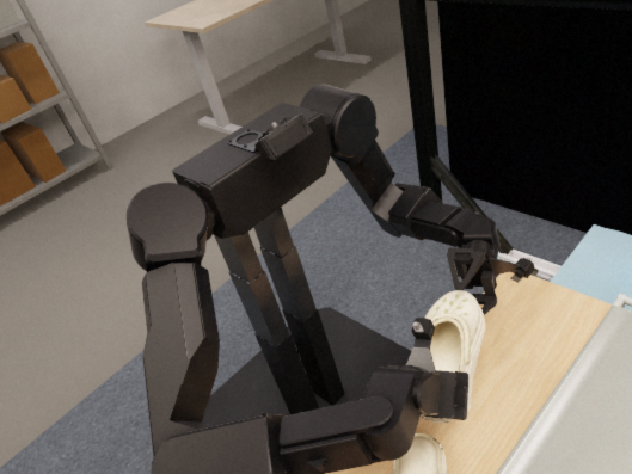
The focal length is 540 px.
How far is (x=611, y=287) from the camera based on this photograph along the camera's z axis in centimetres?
186.9

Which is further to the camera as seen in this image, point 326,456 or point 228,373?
point 228,373

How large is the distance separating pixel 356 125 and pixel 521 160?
1.414 metres

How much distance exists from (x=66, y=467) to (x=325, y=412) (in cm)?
157.6

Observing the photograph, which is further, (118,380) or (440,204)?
(118,380)

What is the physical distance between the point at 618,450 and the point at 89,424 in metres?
1.831

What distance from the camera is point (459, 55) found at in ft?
7.100

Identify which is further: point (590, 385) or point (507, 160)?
point (507, 160)

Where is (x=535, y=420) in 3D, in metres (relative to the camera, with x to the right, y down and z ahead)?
(0.311, 0.260, 0.750)

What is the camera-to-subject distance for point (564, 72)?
6.109 feet

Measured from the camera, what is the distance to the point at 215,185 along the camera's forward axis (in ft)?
2.820

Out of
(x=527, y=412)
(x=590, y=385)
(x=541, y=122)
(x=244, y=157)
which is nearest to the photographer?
(x=590, y=385)

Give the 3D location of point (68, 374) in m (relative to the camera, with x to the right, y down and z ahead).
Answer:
(-1.002, 0.558, 2.236)

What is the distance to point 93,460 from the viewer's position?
1.869m

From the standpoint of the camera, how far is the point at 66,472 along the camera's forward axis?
1856 millimetres

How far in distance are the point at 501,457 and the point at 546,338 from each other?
28.8cm

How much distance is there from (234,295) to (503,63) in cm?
143.0

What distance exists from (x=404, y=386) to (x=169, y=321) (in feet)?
1.131

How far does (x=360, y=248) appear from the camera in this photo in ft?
8.010

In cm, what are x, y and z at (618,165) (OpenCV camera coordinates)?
(108.3, -25.7, 191.6)

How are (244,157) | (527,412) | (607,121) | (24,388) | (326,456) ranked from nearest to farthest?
(326,456) → (244,157) → (527,412) → (607,121) → (24,388)

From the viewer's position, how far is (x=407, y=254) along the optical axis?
2.338m

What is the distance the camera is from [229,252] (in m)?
1.133
